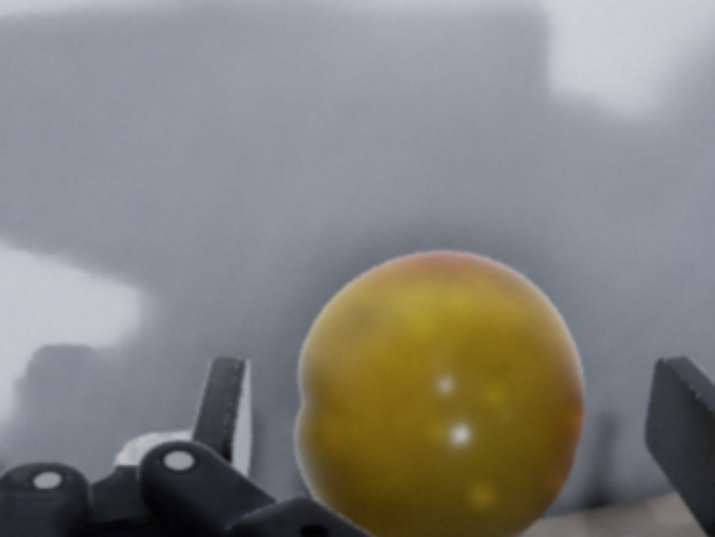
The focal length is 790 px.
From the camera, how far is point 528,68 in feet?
0.550

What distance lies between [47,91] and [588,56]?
0.118 meters

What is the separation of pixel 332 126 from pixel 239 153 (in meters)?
0.021

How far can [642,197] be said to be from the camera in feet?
0.589

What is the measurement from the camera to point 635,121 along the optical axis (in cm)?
17.4

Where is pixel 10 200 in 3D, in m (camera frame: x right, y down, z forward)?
(-0.077, -0.016, 0.165)

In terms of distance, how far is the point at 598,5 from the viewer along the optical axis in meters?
0.165

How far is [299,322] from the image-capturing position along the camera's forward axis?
0.181 metres

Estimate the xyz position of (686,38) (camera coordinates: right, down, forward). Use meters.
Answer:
(0.076, -0.054, 0.169)

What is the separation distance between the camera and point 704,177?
17.9 cm

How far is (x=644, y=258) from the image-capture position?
0.605 ft

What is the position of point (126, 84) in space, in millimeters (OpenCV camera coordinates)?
(-48, -40, 160)

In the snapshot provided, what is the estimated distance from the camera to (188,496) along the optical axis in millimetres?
100

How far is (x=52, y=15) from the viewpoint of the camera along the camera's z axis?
15.4 centimetres
